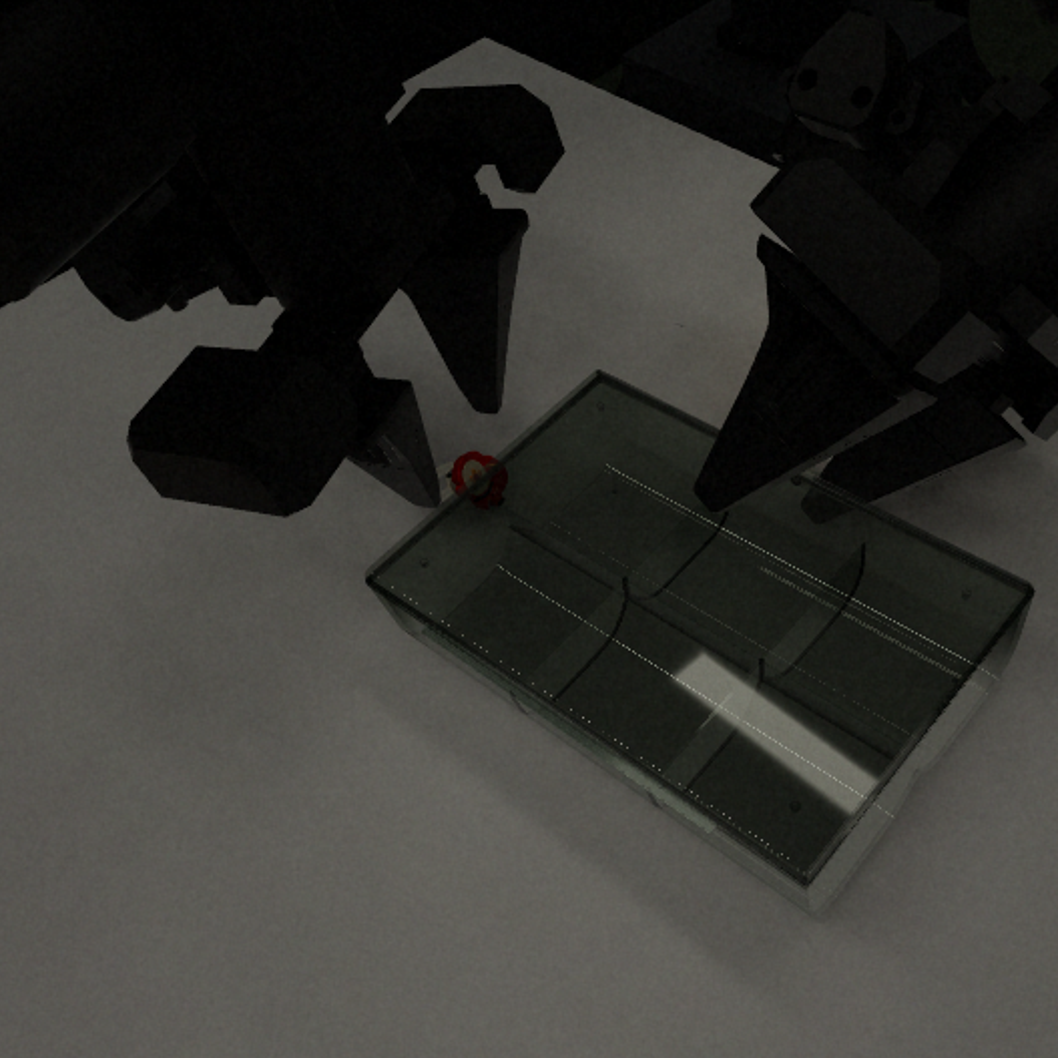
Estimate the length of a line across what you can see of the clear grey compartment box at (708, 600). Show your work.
Actual span ~ 18.1 cm
Endpoints: (500, 453), (937, 762)
Span in the image = sqrt((937 - 500)**2 + (762 - 453)**2) = 535 px
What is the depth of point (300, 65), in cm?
32.8
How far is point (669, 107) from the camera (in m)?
0.700
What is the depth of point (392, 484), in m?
0.435
